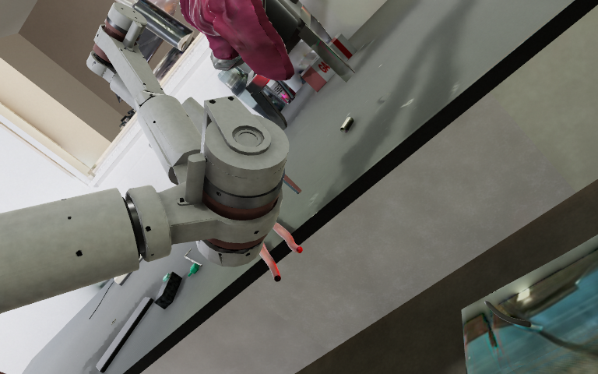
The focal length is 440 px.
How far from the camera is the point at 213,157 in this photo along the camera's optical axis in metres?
0.32

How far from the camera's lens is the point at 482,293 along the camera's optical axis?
1.53 meters

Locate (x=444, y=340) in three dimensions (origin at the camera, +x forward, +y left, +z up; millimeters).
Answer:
(1523, -505, -529)

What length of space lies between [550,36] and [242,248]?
0.43 metres

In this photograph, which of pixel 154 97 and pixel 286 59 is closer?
pixel 154 97

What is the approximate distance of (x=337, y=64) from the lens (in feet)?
3.19

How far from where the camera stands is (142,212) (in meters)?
0.32

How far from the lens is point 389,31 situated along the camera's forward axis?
3.244ft

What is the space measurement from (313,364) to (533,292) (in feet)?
4.44

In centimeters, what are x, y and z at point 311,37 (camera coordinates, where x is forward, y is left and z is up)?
(97.0, -2.7, 32.8)

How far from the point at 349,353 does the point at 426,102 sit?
1.51 metres

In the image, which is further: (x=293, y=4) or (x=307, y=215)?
(x=293, y=4)

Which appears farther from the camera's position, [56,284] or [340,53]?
[340,53]

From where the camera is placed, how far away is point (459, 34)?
2.163 feet

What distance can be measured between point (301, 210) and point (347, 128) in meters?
0.17

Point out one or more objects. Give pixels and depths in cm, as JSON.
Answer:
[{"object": "dark grey metal stand", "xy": [322, 50], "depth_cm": 97.2}, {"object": "black rectangular block", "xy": [164, 302], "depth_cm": 89.3}, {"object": "red handled pliers", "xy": [279, 227], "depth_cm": 66.6}, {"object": "magenta cloth", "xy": [223, 22], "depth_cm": 85.3}, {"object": "dark grey phone", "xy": [106, 356], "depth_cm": 97.6}]

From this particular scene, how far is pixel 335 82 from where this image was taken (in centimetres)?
106.6

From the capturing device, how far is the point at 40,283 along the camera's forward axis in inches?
11.37
